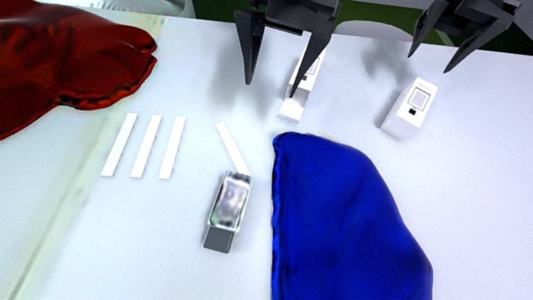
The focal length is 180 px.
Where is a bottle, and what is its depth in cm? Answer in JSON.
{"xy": [230, 196], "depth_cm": 23.1}
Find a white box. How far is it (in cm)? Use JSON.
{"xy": [419, 97], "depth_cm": 33.3}
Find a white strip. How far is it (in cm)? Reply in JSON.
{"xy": [231, 144], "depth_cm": 30.3}
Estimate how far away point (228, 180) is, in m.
0.24
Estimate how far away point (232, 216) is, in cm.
22.0
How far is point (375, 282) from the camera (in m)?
0.18
